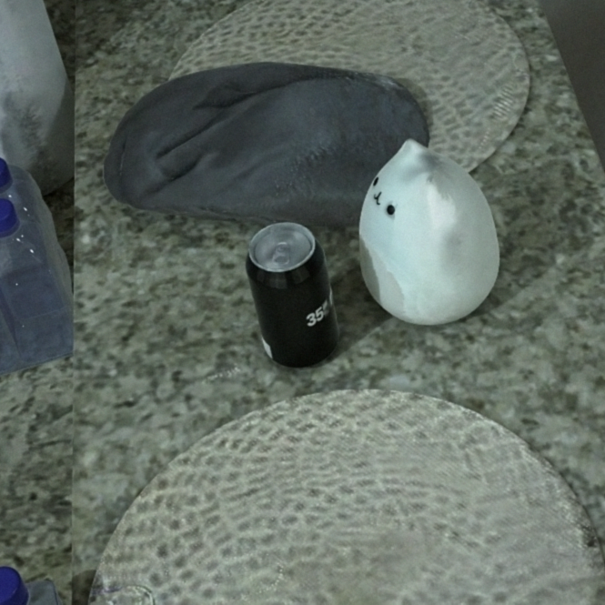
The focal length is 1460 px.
Lengthwise, the drink can comes in at around 5.0 inches.
For the drink can, the width is 2.5 inches.
The picture puts the gray cloth at a depth of 53.1 inches.
